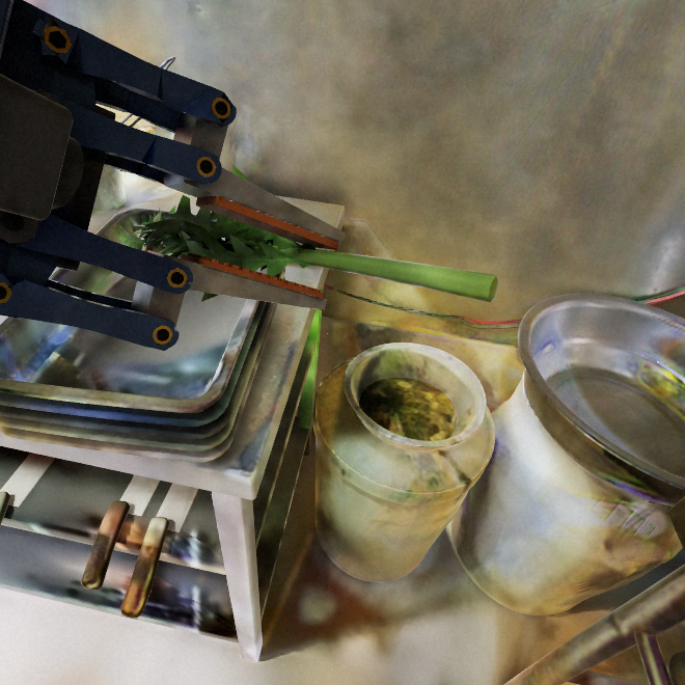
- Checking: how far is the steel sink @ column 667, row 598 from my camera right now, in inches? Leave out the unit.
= 21.3
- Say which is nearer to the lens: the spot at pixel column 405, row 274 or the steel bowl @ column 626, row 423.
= spot at pixel column 405, row 274
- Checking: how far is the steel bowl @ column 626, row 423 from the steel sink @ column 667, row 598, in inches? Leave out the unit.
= 15.1
